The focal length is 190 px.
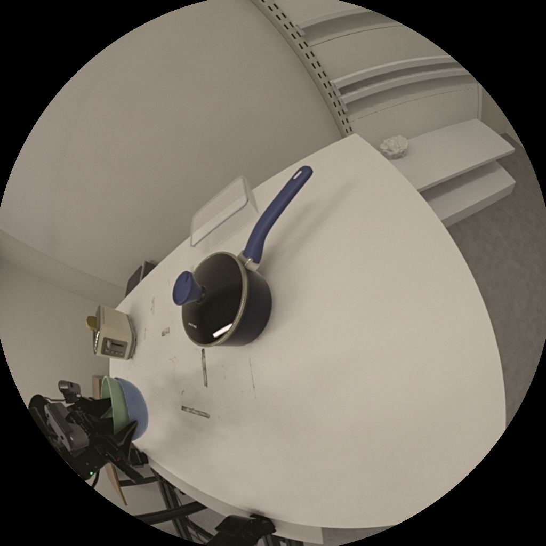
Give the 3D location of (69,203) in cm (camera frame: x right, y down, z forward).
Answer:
(-132.7, -45.3, 68.9)

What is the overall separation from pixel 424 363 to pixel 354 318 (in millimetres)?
124

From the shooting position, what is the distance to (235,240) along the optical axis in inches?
18.29

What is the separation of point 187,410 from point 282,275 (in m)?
0.412

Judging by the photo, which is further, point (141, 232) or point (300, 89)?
point (141, 232)

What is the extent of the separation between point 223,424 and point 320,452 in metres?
0.206

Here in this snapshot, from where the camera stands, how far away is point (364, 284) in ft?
0.865

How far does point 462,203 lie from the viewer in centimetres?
63.3

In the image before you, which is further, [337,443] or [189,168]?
[189,168]

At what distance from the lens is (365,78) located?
1.372 ft

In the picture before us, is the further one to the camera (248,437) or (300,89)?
(300,89)

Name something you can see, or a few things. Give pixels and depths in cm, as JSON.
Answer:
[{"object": "clear plastic container", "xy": [202, 233], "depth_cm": 44.6}, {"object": "dark saucepan", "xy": [249, 257], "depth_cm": 30.1}, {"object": "blue bowl", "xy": [136, 413], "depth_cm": 20.7}, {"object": "glass pot lid", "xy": [215, 290], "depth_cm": 28.7}]

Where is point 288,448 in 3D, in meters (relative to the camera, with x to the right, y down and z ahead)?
(0.026, 0.286, 0.223)

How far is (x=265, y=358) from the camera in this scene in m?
0.311

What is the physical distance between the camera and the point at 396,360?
7.91 inches

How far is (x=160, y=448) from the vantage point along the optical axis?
37.3 cm

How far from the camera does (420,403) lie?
15.7 cm

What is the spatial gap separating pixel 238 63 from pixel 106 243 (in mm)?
1467
